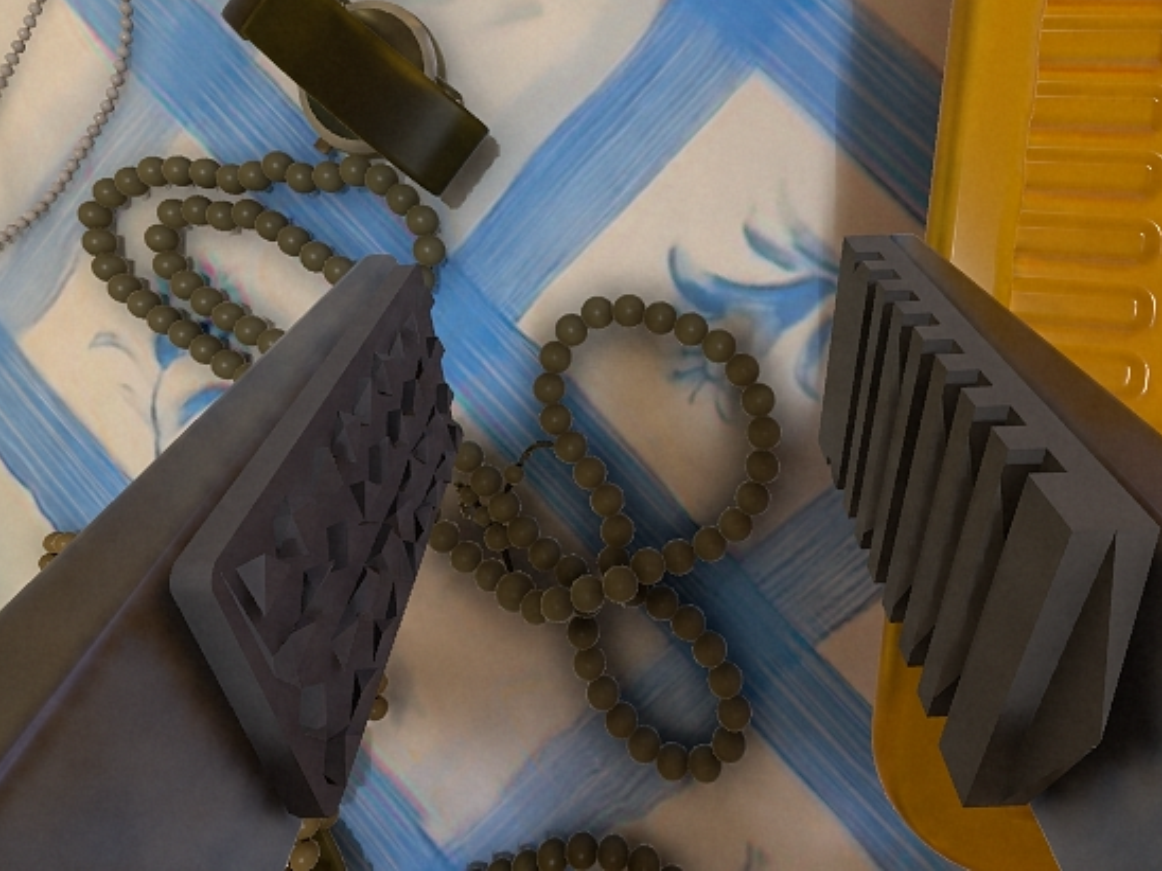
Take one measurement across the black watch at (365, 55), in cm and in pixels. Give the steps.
Physical span ≈ 4.0 cm
Opposite edges: (314, 131), (400, 6)
Apparent span = √((400 − 314)² + (131 − 6)²) = 152 px
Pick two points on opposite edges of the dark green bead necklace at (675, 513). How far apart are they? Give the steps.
Physical span ≈ 7.2 cm
Opposite edges: (561, 622), (775, 419)
Apparent span = √((775 − 561)² + (622 − 419)²) = 295 px
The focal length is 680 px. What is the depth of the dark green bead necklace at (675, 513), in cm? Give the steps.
Depth = focal length × physical span ÷ apparent span = 680 × 7.2 ÷ 295 = 16.6 cm
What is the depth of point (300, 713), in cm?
3.9
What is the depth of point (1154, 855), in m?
0.032
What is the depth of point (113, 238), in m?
0.202
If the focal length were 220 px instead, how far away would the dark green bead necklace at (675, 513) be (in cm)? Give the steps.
Depth = focal length × physical span ÷ apparent span = 220 × 7.2 ÷ 295 = 5.4 cm
